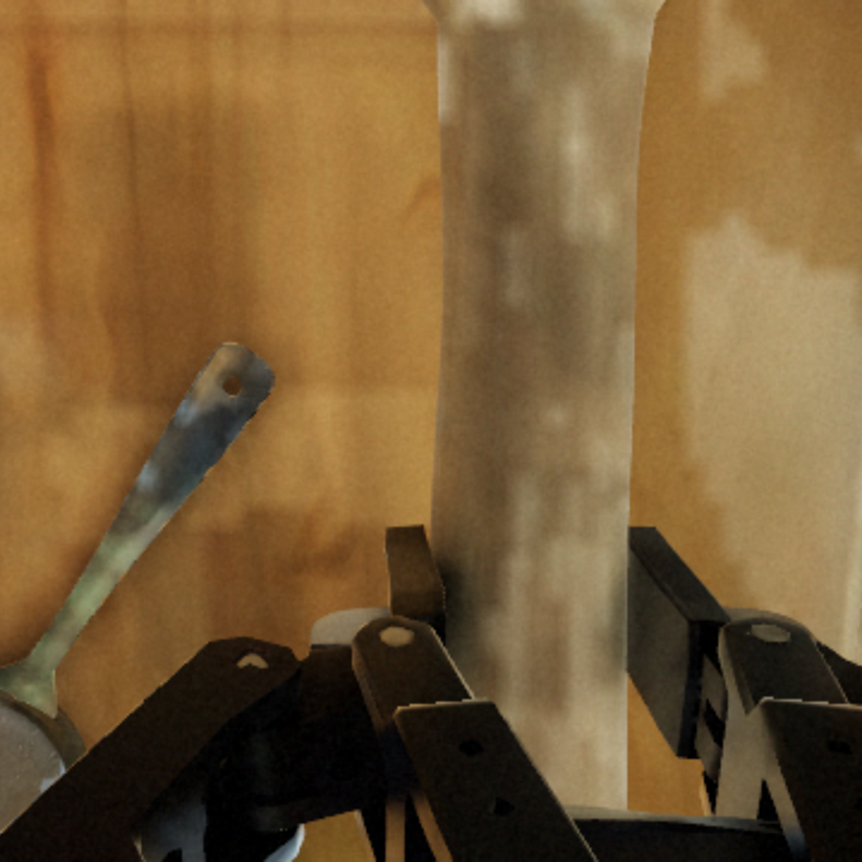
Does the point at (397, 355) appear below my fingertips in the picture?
no
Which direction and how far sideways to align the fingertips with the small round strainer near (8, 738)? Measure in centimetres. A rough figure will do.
left 11
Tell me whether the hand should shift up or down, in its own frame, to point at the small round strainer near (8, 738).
down
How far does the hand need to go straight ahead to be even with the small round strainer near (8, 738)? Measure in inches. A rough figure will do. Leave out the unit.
2
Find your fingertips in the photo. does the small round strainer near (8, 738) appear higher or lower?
lower
